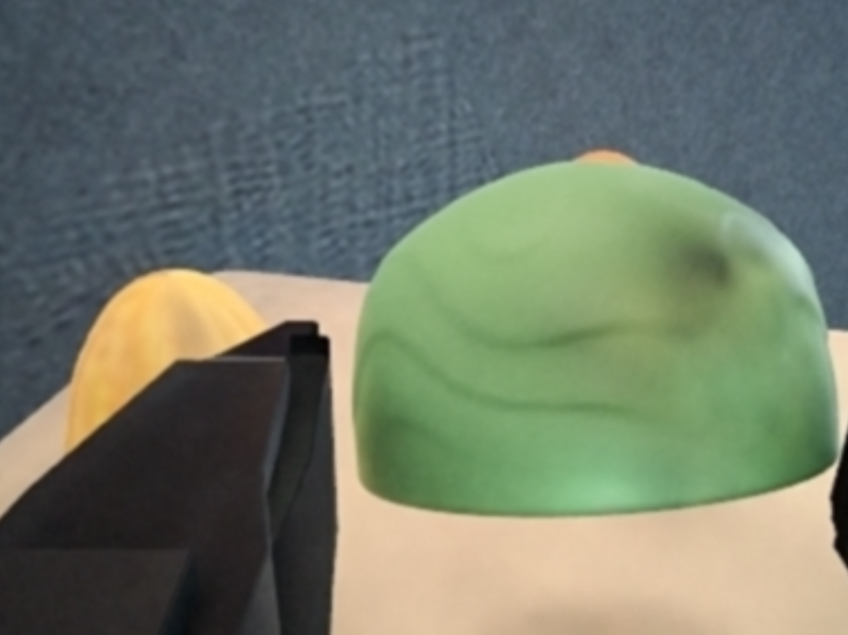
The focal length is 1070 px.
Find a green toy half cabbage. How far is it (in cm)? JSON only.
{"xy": [667, 290], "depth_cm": 9.2}
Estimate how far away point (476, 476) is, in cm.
9.2
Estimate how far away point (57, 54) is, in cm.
24.4
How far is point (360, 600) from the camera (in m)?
0.138
